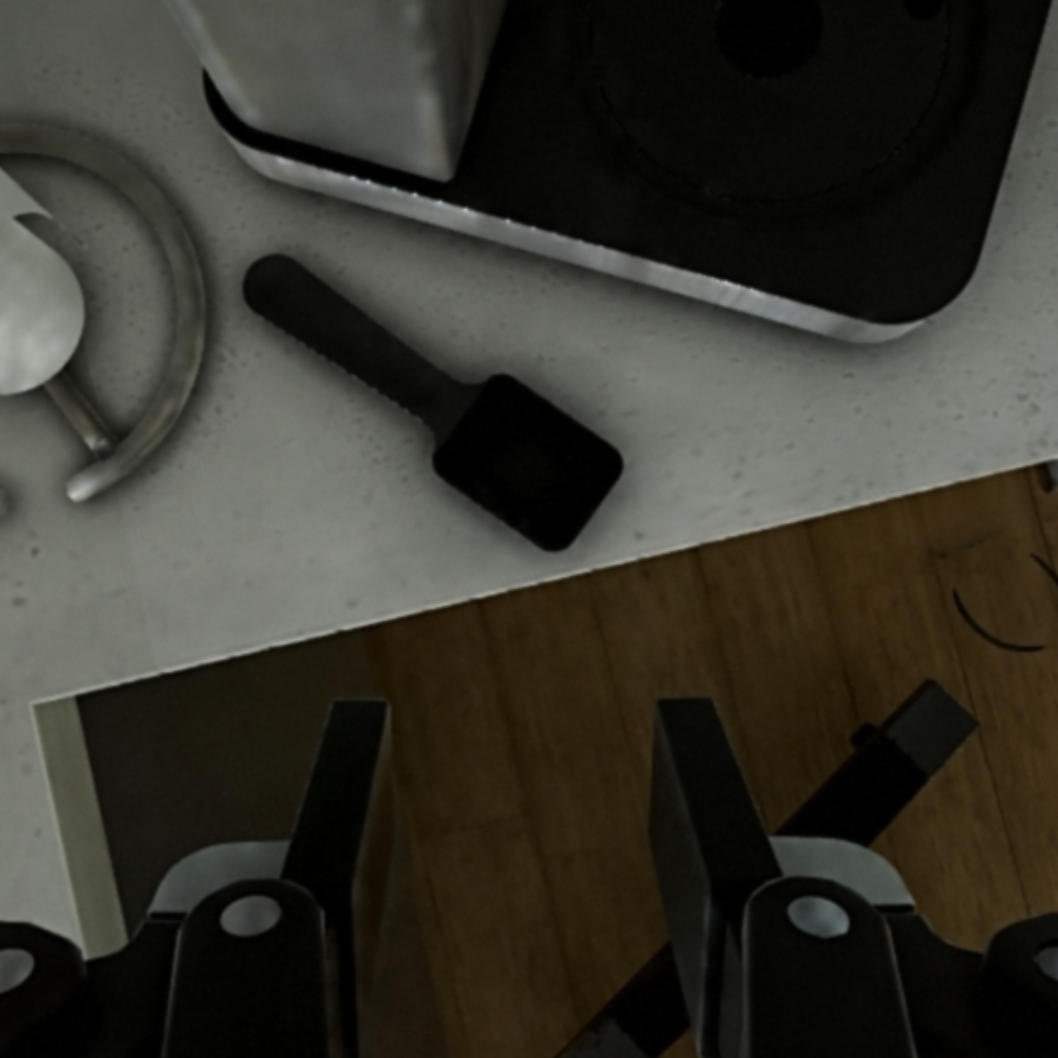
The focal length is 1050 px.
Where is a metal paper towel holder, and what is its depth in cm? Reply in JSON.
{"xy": [90, 483], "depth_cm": 36.7}
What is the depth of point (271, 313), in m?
0.370
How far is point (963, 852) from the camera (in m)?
1.255
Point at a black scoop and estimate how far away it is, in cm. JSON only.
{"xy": [544, 485], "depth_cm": 36.7}
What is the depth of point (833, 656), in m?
1.270
